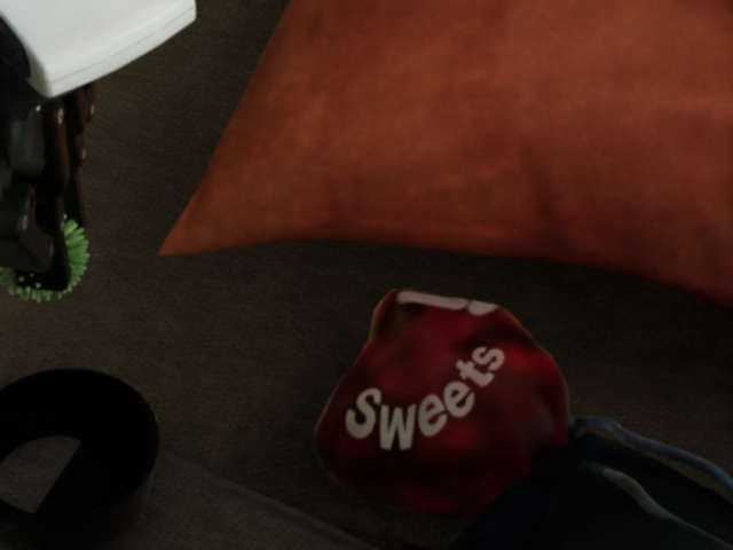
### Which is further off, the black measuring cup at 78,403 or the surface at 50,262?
The black measuring cup at 78,403.

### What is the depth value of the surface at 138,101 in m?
~1.48 metres.

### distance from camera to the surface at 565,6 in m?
~1.28 metres.

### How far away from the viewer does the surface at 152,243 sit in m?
~1.42 metres.

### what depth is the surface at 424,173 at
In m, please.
~1.27 metres.

